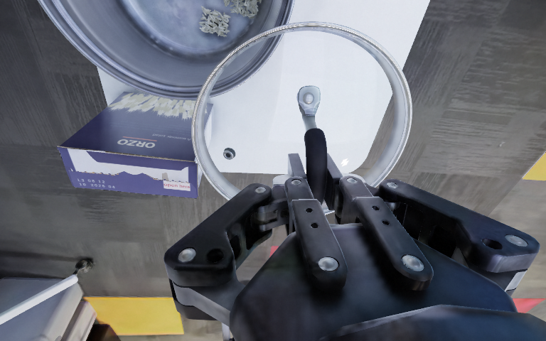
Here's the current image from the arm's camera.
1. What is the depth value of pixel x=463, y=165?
1208 mm.
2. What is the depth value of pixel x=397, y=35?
284 mm.
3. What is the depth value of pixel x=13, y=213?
1229 mm.
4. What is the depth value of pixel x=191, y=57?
276 mm.
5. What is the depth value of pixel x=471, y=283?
76 mm.
